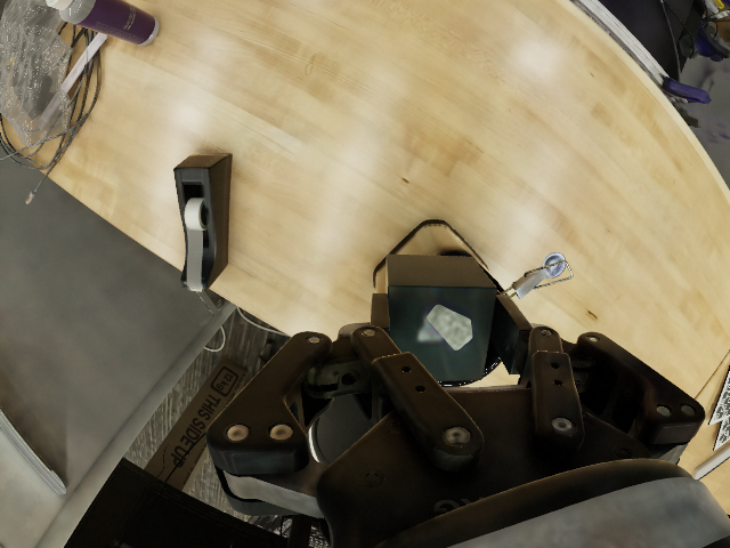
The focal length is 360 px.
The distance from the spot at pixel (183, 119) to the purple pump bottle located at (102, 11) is 179 millimetres.
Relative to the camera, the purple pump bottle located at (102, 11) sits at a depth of 236 millimetres.
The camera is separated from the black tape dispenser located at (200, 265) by 387 millimetres.
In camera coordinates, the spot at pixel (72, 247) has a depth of 746 millimetres.
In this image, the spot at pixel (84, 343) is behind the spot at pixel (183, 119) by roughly 278 millimetres.
